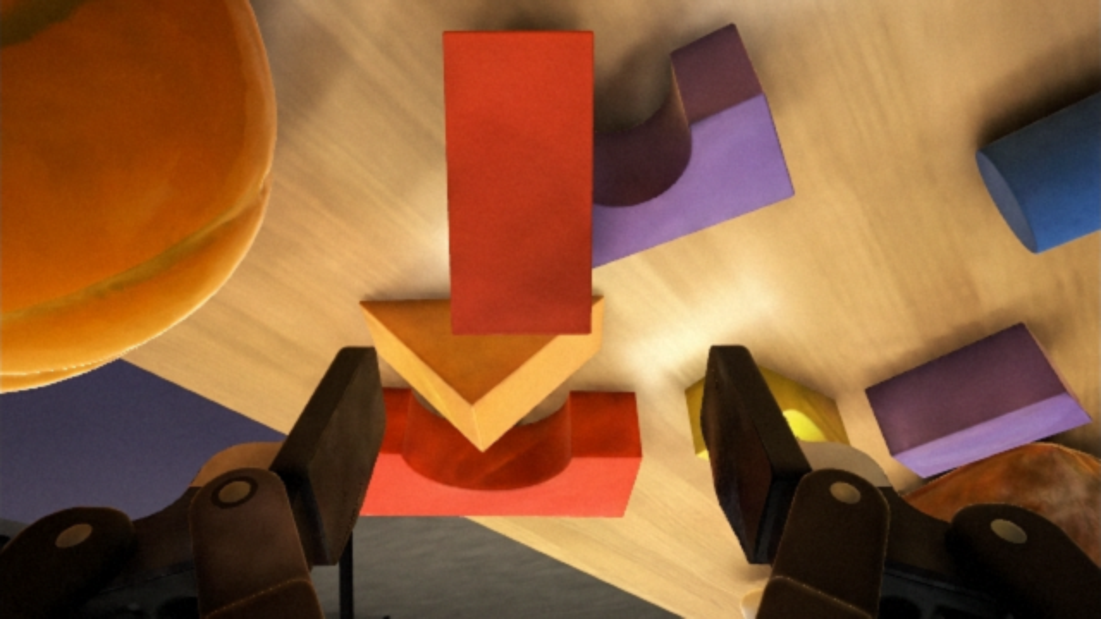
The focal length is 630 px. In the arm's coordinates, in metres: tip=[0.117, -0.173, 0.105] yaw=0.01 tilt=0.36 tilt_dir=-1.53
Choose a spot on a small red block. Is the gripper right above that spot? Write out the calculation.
Small red block: pixel (534, 184)
Where the gripper would land: (543, 249)
Gap right in the image ≈ -0.003 m
Gap up in the image ≈ 0.012 m
Image right, in the arm's axes = (cos(yaw), sin(yaw)) = (cos(0.01), sin(0.01)) = (1.000, 0.010)
Image up, in the arm's axes = (-sin(yaw), cos(yaw)) = (-0.010, 1.000)
Move = gap right × image right + gap up × image up = -0.003 × (1.000, 0.010) + 0.012 × (-0.010, 1.000) = (-0.003, 0.012) m
Target = tip + move = (0.117, -0.173) + (-0.003, 0.012) = (0.114, -0.161) m
Distance to move = √((-0.003)² + 0.012²) = 0.012 m
Lined up (within 0.02 m)? 0.012 < 0.02, so yes
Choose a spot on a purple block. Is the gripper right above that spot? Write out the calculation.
Purple block: pixel (981, 418)
Where the gripper would land: (543, 249)
Gap right in the image ≈ 0.194 m
Gap up in the image ≈ -0.133 m
Image right, in the arm's axes = (cos(yaw), sin(yaw)) = (cos(0.01), sin(0.01)) = (1.000, 0.010)
Image up, in the arm's axes = (-sin(yaw), cos(yaw)) = (-0.010, 1.000)
Move = gap right × image right + gap up × image up = 0.194 × (1.000, 0.010) + (-0.133) × (-0.010, 1.000) = (0.195, -0.131) m
Target = tip + move = (0.117, -0.173) + (0.195, -0.131) = (0.312, -0.304) m
Distance to move = √(0.195² + (-0.131)²) = 0.235 m
Lined up (within 0.02 m)? 0.235 ≥ 0.02, so no
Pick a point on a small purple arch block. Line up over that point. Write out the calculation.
Small purple arch block: pixel (682, 172)
Where the gripper would land: (543, 249)
Gap right in the image ≈ 0.038 m
Gap up in the image ≈ 0.004 m
Image right, in the arm's axes = (cos(yaw), sin(yaw)) = (cos(0.01), sin(0.01)) = (1.000, 0.010)
Image up, in the arm's axes = (-sin(yaw), cos(yaw)) = (-0.010, 1.000)
Move = gap right × image right + gap up × image up = 0.038 × (1.000, 0.010) + 0.004 × (-0.010, 1.000) = (0.038, 0.004) m
Target = tip + move = (0.117, -0.173) + (0.038, 0.004) = (0.155, -0.169) m
Distance to move = √(0.038² + 0.004²) = 0.038 m
Lined up to begin with (within 0.02 m)? 0.038 ≥ 0.02, so no
